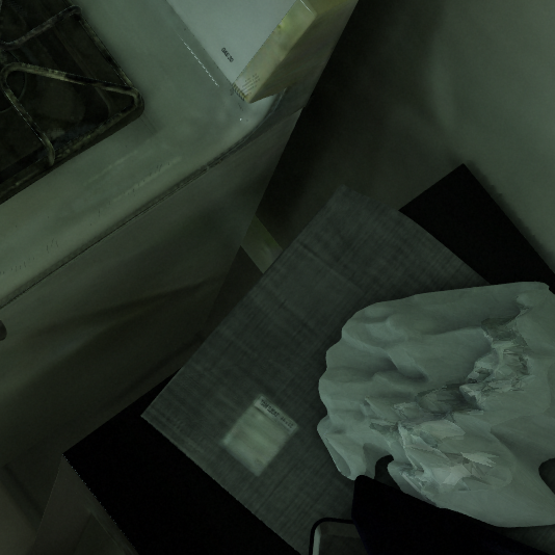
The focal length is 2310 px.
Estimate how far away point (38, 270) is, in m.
2.060
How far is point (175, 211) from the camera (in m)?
2.204
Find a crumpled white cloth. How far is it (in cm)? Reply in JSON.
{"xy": [522, 339], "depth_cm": 217.2}
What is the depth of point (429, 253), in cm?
227.4
